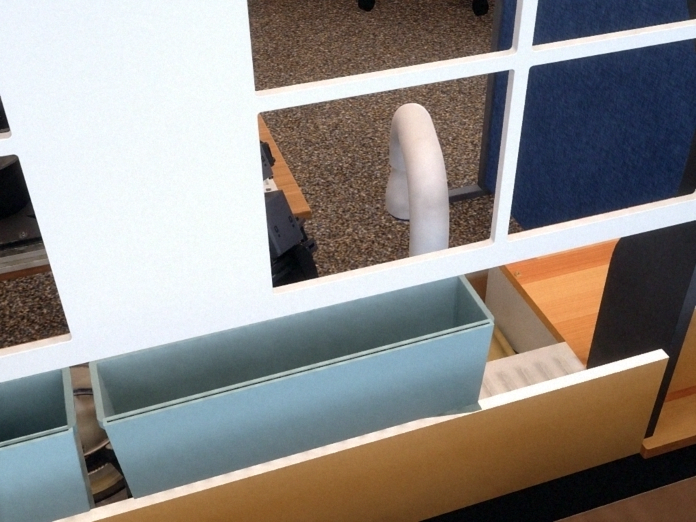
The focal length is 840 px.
the tap spout seen at (405, 192) z-depth (cm) = 65.0
lens-to-spot at (531, 291) distance (cm) = 80.7
further back: the spot at (287, 266) or the spot at (191, 91) = spot at (287, 266)
the spot at (61, 293) depth value (cm) = 40.3
farther item, the spot at (241, 279) vs the spot at (674, 3) = spot at (674, 3)
the spot at (128, 341) camera range (cm) = 43.4
